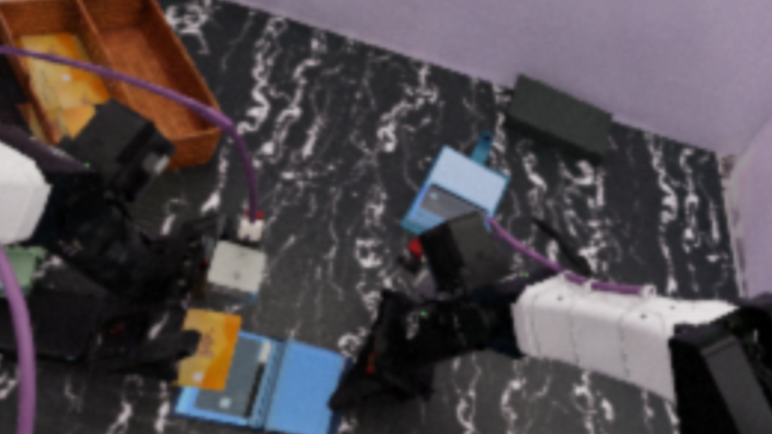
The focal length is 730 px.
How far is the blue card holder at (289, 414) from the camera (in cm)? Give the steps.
Actual size ~ 10.3 cm
Edge pixels: (252, 433), (272, 336)
Size in pixels = sqrt((272 - 252)**2 + (433 - 336)**2) = 99 px
Distance from the camera = focal length * actual size / size in pixels = 730 * 10.3 / 99 = 75.9 cm
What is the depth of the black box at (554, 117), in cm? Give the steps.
Actual size ~ 16.0 cm
Edge pixels: (511, 99), (608, 141)
Size in pixels = sqrt((608 - 511)**2 + (141 - 99)**2) = 106 px
Distance from the camera = focal length * actual size / size in pixels = 730 * 16.0 / 106 = 110.2 cm
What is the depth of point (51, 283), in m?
0.74
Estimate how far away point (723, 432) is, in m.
0.41
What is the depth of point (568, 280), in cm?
57.1
